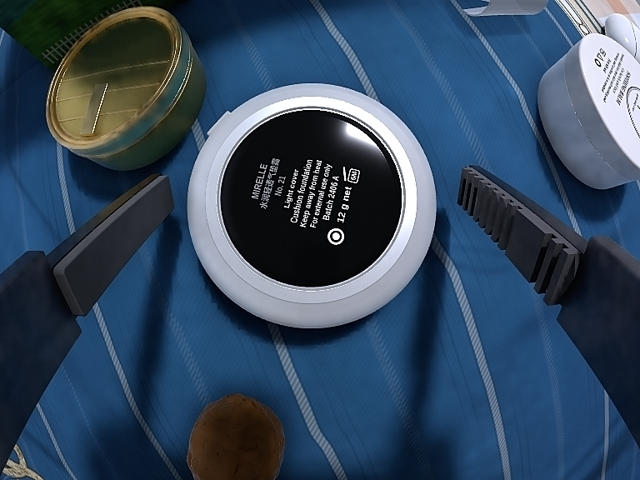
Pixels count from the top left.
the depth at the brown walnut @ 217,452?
about 7.9 cm
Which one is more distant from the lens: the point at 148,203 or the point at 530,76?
the point at 530,76
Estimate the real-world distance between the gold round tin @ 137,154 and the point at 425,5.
about 14.6 cm
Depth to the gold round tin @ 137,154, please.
about 10.4 cm
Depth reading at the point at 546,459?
about 10.7 cm
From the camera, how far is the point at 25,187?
about 11.4 cm
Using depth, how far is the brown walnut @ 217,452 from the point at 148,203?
about 7.5 cm
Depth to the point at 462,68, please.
about 12.1 cm
